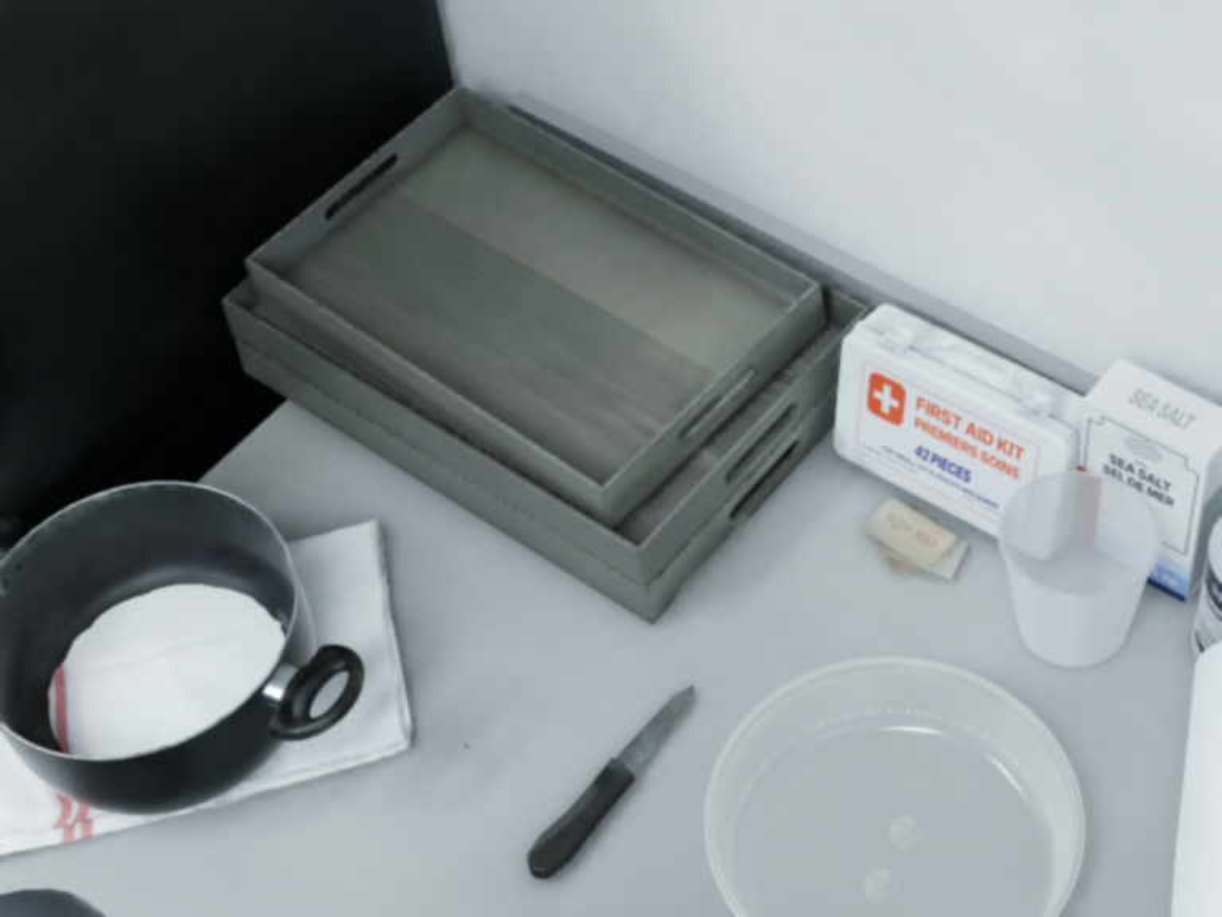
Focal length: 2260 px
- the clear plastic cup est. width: 0.1 meters
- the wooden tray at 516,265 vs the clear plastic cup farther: the wooden tray
